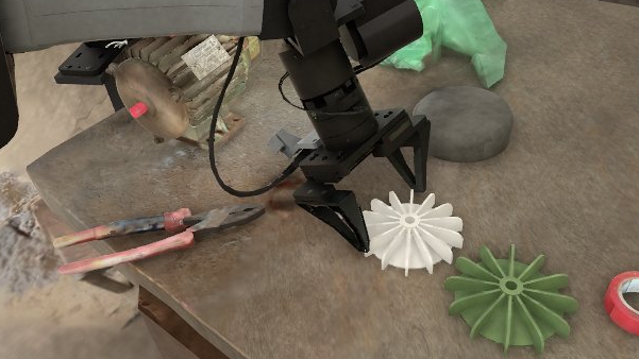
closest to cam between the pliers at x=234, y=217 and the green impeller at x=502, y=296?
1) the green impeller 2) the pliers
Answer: 1
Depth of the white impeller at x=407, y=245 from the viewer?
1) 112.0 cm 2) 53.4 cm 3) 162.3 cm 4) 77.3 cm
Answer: 2
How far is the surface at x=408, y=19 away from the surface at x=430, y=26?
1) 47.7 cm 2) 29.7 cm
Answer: 2
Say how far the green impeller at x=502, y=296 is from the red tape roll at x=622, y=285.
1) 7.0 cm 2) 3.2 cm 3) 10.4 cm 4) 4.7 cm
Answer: 3
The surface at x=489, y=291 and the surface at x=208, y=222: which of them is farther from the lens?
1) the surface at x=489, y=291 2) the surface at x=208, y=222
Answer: 2
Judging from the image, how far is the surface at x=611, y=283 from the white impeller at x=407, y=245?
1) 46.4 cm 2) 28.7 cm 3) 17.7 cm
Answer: 3
